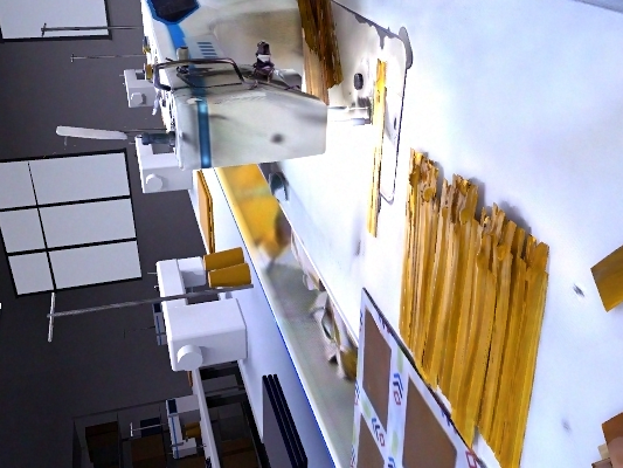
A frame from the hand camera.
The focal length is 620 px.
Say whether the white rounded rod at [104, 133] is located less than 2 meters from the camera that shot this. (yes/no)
yes

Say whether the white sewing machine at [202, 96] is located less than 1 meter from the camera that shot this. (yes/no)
yes

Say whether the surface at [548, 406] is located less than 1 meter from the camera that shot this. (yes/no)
yes

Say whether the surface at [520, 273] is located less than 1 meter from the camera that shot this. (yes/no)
yes

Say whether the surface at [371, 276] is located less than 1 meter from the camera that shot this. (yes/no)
yes

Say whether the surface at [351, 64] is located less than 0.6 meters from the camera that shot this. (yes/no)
no

